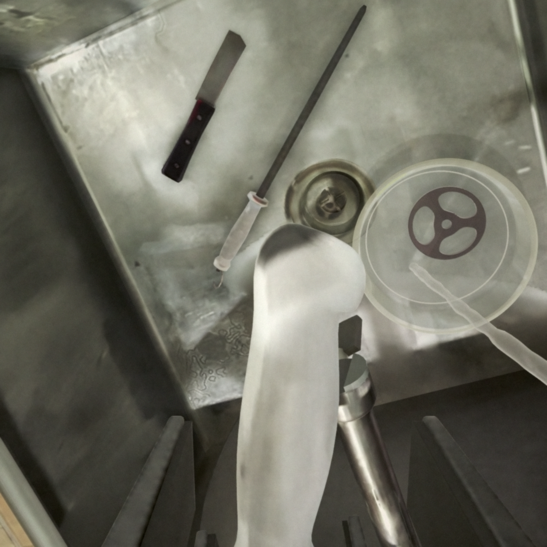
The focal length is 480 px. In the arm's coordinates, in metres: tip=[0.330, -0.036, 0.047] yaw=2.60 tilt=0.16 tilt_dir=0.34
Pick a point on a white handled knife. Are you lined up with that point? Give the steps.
White handled knife: at (278, 485)
Going straight down, the gripper lands at: (304, 438)
Offset right in the image: about -0.008 m
Offset up in the image: about -0.019 m
Image right, in the arm's axes = (cos(yaw), sin(yaw)) = (cos(2.60), sin(2.60)) = (-0.857, 0.516)
Image up, in the arm's axes = (-sin(yaw), cos(yaw)) = (-0.516, -0.857)
Move = offset right * image right + offset up * image up = -0.008 * (-0.857, 0.516) + (-0.019) * (-0.516, -0.857) = (0.017, 0.012) m
Goal = tip + move = (0.330, -0.036) + (0.017, 0.012) = (0.347, -0.024) m
Length of the move = sqrt(0.017^2 + 0.012^2) = 0.021 m
Lined up (within 0.02 m)? 0.021 >= 0.02, so no
